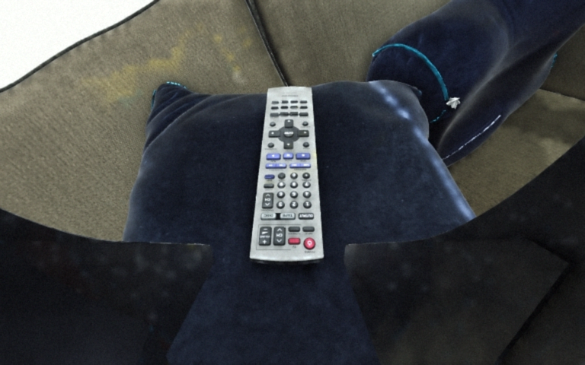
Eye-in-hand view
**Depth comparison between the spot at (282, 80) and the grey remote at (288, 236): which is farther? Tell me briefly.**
It's the spot at (282, 80).

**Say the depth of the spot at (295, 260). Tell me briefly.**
The depth is 0.133m.

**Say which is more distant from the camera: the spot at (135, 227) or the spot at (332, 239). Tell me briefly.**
I think the spot at (135, 227).

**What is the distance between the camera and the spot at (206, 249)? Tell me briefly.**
I'd say 0.105m.

